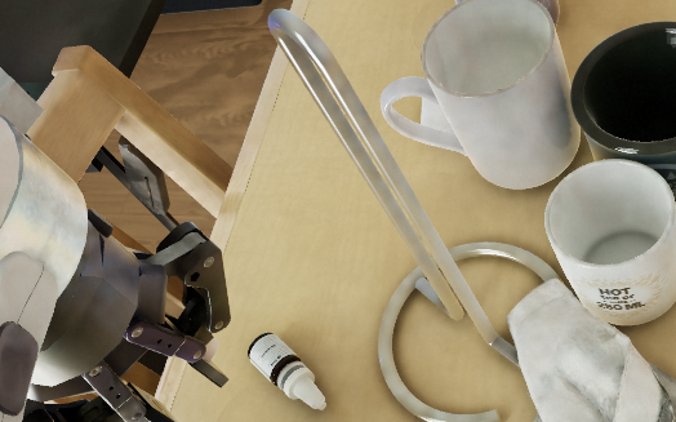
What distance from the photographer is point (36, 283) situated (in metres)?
0.372

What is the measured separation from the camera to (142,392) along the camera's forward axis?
21.15 inches

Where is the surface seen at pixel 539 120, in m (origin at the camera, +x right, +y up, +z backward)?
(0.131, 0.059, -0.630)

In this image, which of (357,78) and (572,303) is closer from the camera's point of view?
(572,303)

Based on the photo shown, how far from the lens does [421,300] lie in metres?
0.686

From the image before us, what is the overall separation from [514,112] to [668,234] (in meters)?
0.127

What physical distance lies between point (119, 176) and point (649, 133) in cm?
52.7

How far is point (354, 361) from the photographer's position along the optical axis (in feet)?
2.232

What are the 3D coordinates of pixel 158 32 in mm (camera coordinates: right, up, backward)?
(-408, 405, -2241)

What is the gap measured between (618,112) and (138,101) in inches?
16.45

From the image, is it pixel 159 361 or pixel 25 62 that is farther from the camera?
pixel 159 361

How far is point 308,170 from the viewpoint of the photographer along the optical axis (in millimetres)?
790

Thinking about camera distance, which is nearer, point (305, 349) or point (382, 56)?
point (305, 349)

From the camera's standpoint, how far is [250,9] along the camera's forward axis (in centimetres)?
216.2

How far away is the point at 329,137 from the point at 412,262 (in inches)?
5.88

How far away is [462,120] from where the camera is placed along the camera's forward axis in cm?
63.5

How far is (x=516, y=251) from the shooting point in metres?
0.666

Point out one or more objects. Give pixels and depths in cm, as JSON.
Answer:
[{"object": "white printed mug", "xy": [610, 208], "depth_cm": 62.6}, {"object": "metal paper towel holder", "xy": [290, 26], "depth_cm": 41.3}, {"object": "large white mug", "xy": [524, 80], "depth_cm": 59.7}]
